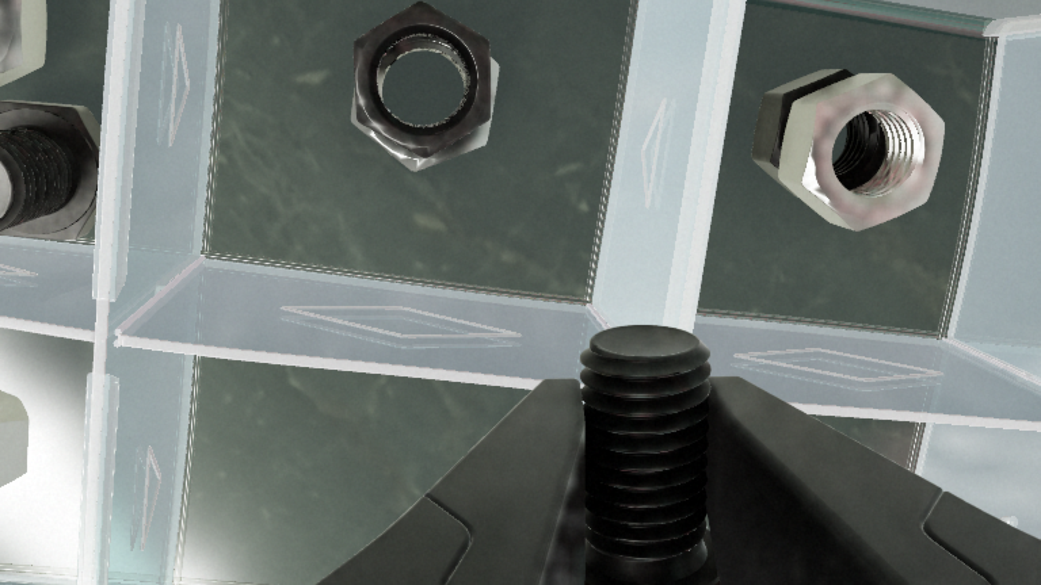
**Find the distance between the dark nut at (372, 111) and the camera. [mm]**
147

**Quick check: width of the silver nut at (902, 119) (mm)?**
26

**how far away is the silver nut at (902, 119) from the dark nut at (372, 111)
[mm]**
86

